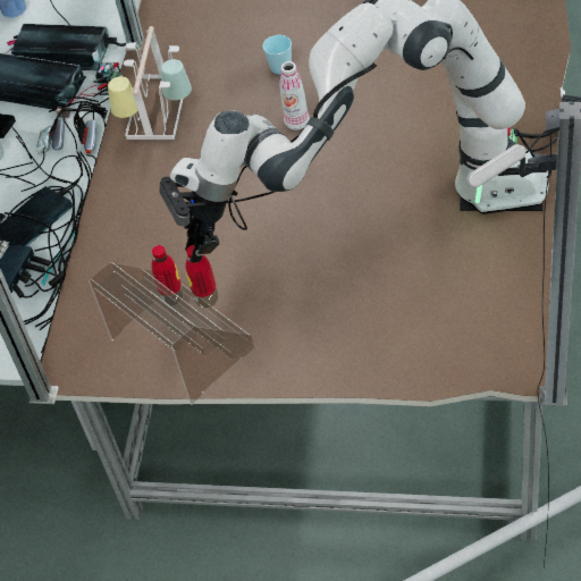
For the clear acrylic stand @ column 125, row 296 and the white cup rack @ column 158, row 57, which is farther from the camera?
the white cup rack
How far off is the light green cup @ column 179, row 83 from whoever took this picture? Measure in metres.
about 3.59 meters
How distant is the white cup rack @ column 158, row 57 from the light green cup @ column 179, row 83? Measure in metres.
about 0.17 meters
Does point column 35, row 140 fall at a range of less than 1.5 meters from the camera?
no
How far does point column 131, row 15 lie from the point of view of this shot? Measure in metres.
about 3.78 meters
